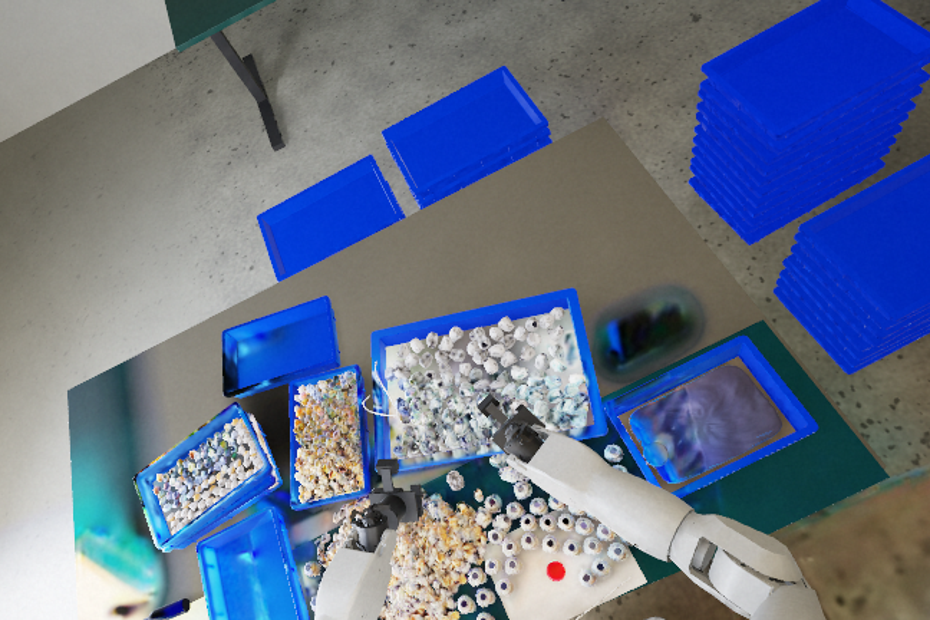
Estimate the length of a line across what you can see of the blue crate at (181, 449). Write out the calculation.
True size ~ 35.5 cm
Edges: (146, 516), (258, 435)
Size in pixels = sqrt((258 - 146)**2 + (516 - 435)**2) = 138 px
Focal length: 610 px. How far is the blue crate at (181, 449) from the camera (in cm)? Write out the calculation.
Distance = focal length * true size / size in pixels = 610 * 35.5 / 138 = 156.9 cm
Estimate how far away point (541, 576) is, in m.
1.376
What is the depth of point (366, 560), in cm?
109.9
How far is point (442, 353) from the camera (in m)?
1.634
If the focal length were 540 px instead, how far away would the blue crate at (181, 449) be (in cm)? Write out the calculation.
Distance = focal length * true size / size in pixels = 540 * 35.5 / 138 = 138.9 cm
